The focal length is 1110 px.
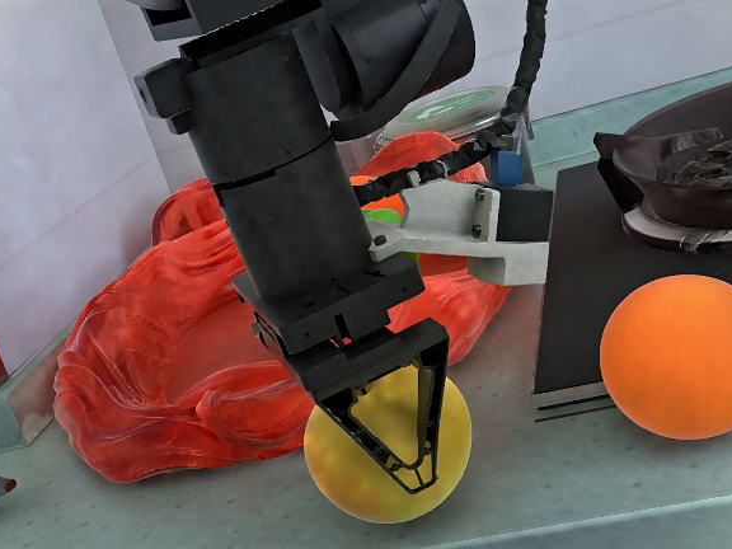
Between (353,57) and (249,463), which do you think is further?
(249,463)

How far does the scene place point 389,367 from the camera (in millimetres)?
451

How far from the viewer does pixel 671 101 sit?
1.029 meters

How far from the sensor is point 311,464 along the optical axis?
0.506m

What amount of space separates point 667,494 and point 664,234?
0.282 metres

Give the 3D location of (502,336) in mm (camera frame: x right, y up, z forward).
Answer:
(87, -39, 705)

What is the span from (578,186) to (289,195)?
51.5 cm

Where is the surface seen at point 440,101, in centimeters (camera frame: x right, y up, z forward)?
(6.9, 16.2, 103.1)

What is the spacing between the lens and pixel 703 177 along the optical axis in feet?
2.527

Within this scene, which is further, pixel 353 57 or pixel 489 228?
pixel 489 228

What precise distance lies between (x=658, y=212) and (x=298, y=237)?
0.364 m

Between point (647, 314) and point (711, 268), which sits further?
point (711, 268)

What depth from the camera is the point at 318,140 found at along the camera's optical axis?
461 millimetres

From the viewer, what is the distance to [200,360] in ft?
2.763

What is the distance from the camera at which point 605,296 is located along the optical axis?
683mm

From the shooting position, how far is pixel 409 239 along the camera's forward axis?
0.480m

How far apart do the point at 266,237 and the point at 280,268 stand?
0.049 feet
